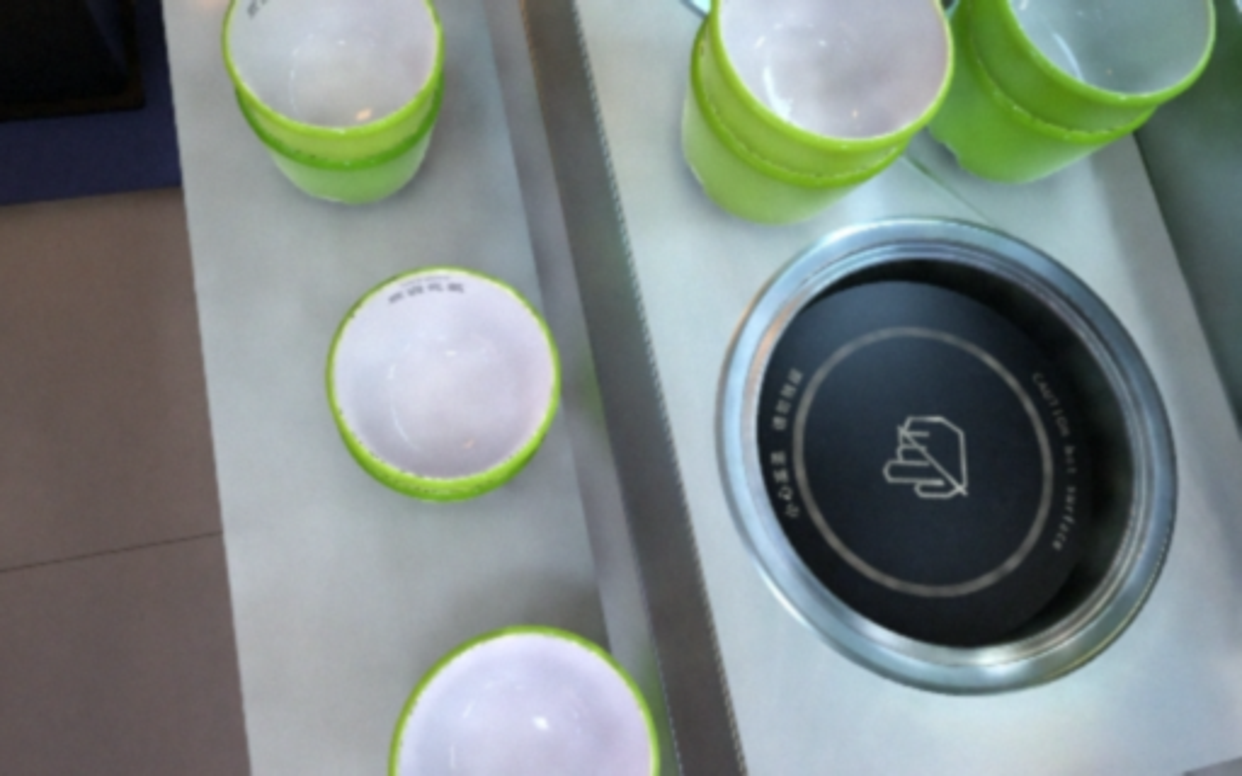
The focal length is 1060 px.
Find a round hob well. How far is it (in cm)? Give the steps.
Location: (1032, 512)
Edges: (768, 278), (1122, 632)
Size in pixels = √((1122 - 768)² + (632 - 278)²) = 501 px
Physical size ≈ 24.4 cm
Distance = focal length × physical size / size in pixels = 1060 × 24.4 / 501 = 51.6 cm
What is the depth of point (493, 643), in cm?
45.0
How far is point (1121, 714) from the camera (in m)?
0.505
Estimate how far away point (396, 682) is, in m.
0.563
